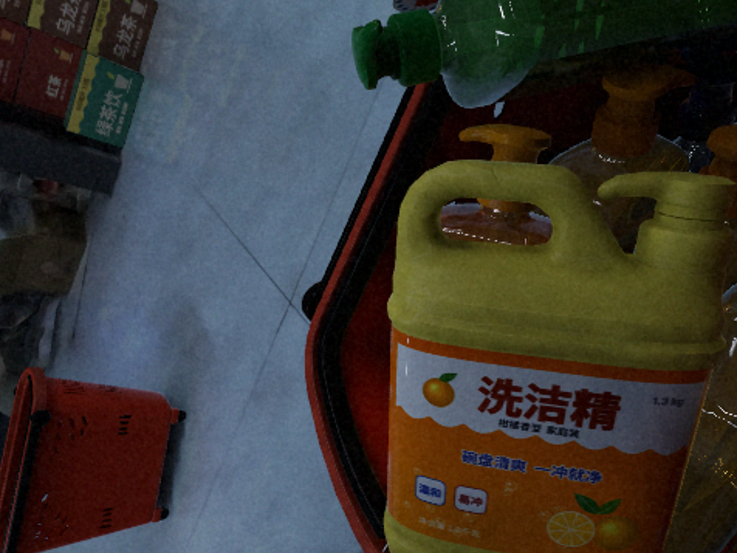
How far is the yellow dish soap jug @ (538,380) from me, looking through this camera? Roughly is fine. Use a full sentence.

The scene depth at the yellow dish soap jug @ (538,380) is 0.2 metres.

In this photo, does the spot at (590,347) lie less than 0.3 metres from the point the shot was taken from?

yep

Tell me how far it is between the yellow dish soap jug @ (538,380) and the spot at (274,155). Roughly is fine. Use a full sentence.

The distance of the yellow dish soap jug @ (538,380) from the spot at (274,155) is about 1.2 metres.

